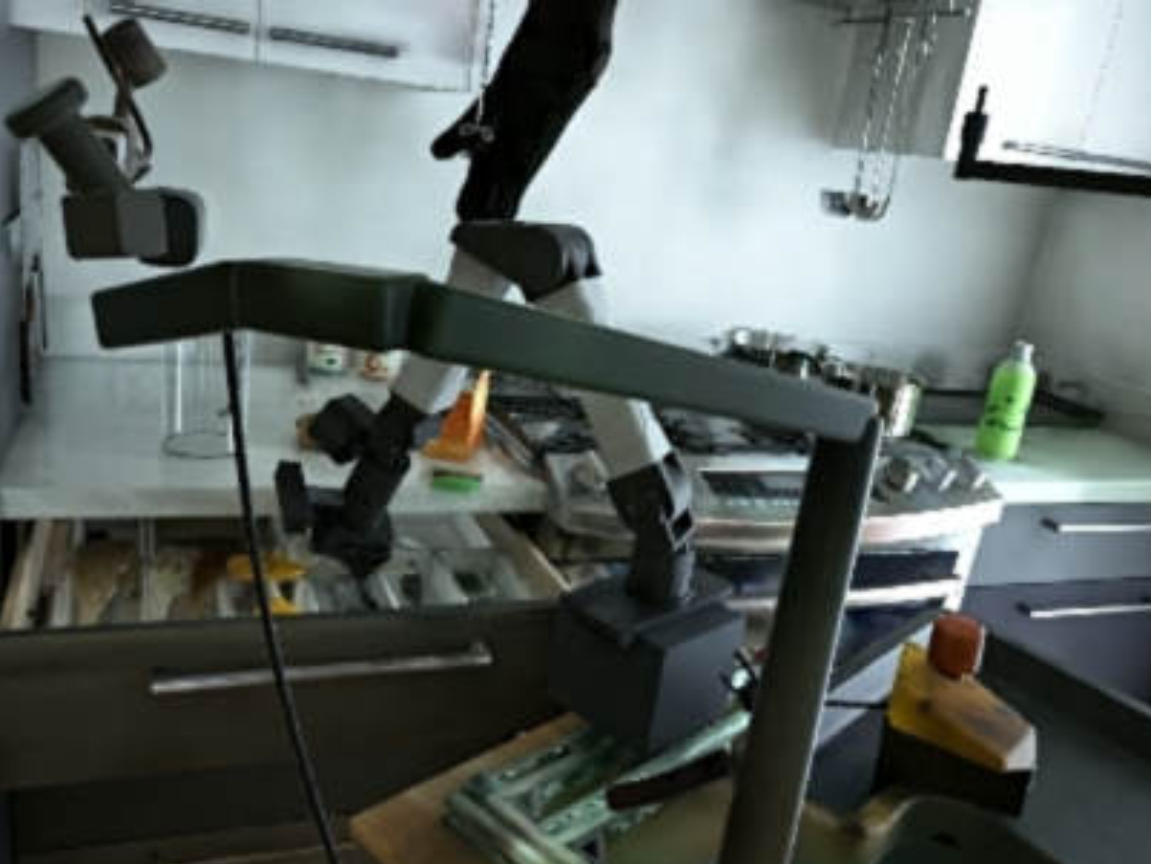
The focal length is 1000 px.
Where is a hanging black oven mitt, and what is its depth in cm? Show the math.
Location: (558, 35)
Opposite edges: (491, 80), (565, 126)
Size in pixels = sqrt((565 - 491)**2 + (126 - 80)**2) = 87 px
Real size ~ 13.7 cm
Depth = focal length * real size / size in pixels = 1000 * 13.7 / 87 = 157.5 cm
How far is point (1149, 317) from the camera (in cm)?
208.8
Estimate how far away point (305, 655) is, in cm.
102.2
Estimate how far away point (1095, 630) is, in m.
1.90
